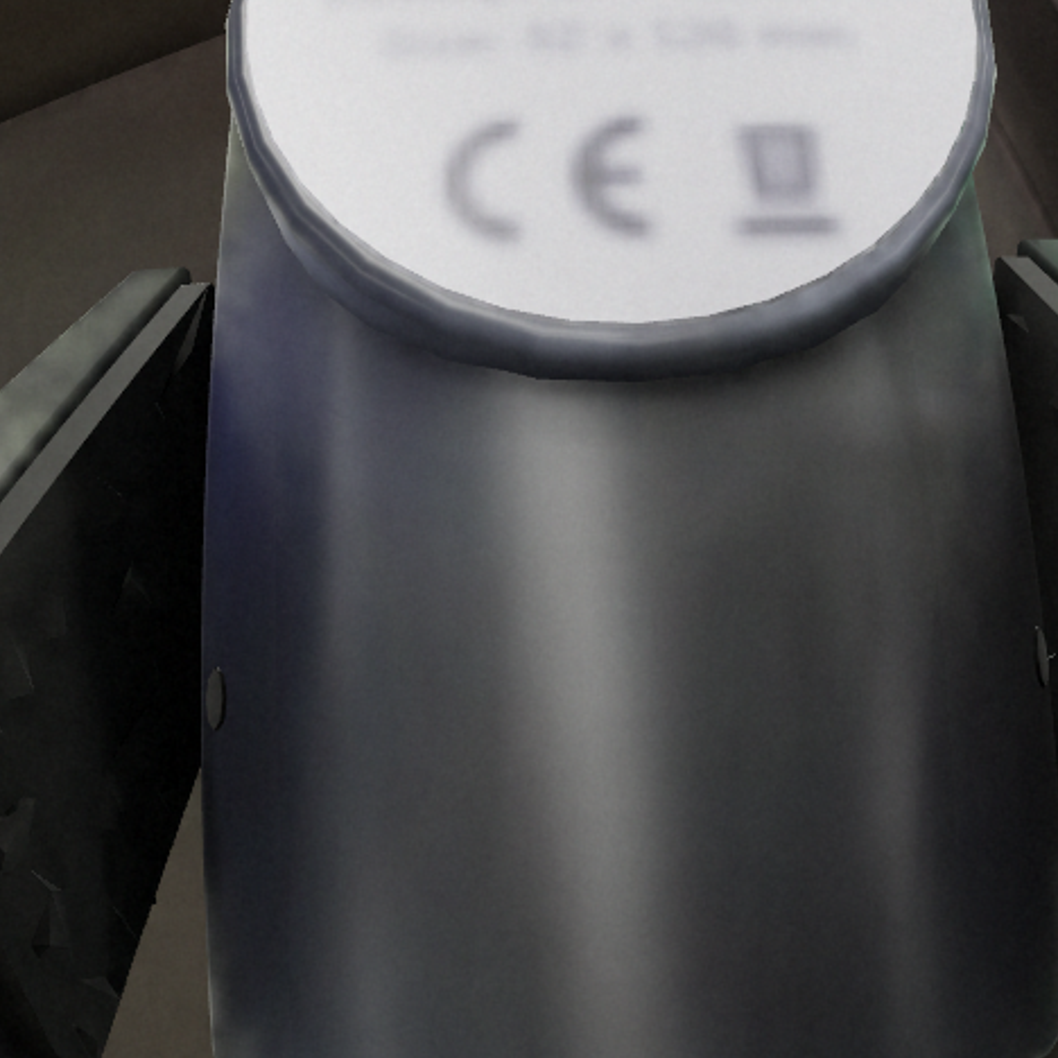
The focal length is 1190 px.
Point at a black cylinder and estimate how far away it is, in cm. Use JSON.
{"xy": [708, 114], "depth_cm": 4.9}
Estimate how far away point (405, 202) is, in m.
0.048
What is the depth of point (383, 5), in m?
0.051
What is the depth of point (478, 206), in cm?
4.8
